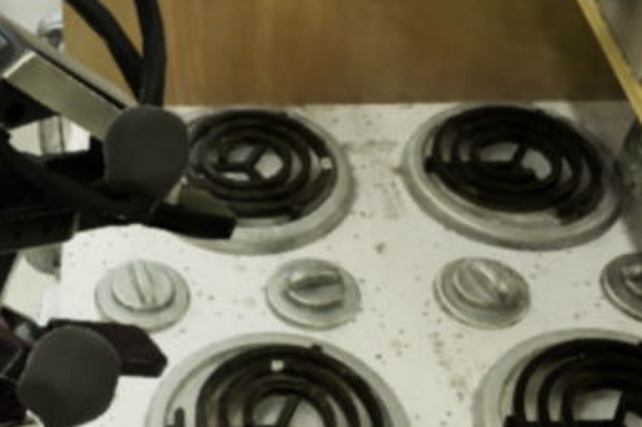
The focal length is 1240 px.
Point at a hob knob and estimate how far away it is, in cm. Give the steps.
Location: (496, 293)
Opposite edges: (456, 271), (512, 299)
Span in the image = √((512 - 456)² + (299 - 271)²) = 63 px
True span ≈ 3.5 cm
Distance from the camera = focal length · true span / span in the image = 1240 · 3.5 / 63 = 68.9 cm
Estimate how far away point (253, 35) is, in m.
0.801
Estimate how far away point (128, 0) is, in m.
0.783
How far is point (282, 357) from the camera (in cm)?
64.5
